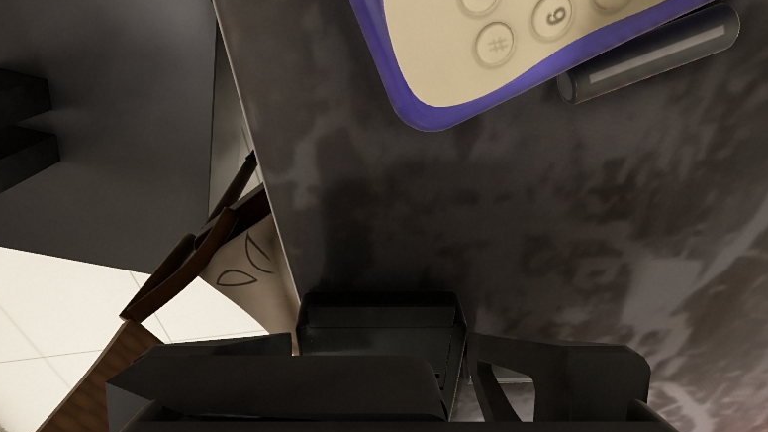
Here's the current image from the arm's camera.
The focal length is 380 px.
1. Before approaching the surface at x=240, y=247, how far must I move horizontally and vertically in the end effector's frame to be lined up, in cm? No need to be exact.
Left by 16 cm, down by 2 cm
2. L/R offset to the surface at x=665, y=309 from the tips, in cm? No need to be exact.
Right by 15 cm
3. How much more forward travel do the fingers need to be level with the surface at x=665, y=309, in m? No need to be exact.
0.03 m
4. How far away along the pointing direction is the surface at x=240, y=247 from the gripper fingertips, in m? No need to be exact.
0.32 m
